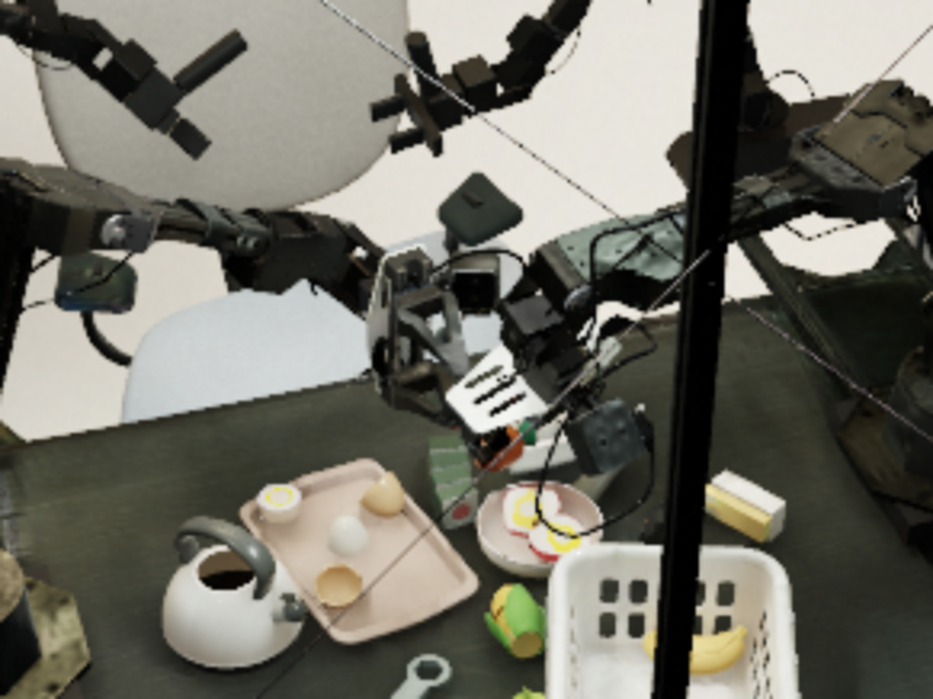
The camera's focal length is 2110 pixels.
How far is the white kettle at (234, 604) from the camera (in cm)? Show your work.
Actual size ≈ 13.3 cm
Edges: (224, 676), (246, 532)
Size in the image = √((246 − 224)² + (676 − 532)²) = 146 px
Depth = focal length × actual size / size in the image = 2110 × 13.3 / 146 = 192.2 cm
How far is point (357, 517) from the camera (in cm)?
199.1
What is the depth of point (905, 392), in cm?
193.9
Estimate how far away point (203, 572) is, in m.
1.917
